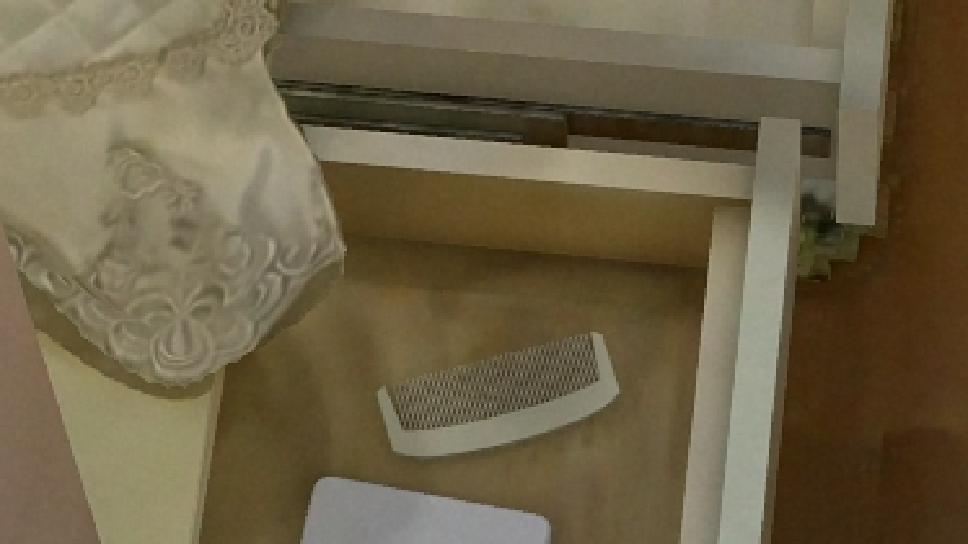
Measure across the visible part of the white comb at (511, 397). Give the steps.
Real size ~ 11.1 cm
Opposite edges: (385, 431), (613, 371)
Size in pixels = sqrt((613 - 385)**2 + (431 - 371)**2) = 236 px
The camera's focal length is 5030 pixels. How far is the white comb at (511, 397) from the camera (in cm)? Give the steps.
Distance from the camera = focal length * real size / size in pixels = 5030 * 11.1 / 236 = 236.6 cm
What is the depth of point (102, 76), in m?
2.362
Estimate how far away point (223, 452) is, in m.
2.396
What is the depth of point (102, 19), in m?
2.377
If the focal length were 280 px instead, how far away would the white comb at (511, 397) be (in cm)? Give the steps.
Distance from the camera = focal length * real size / size in pixels = 280 * 11.1 / 236 = 13.2 cm
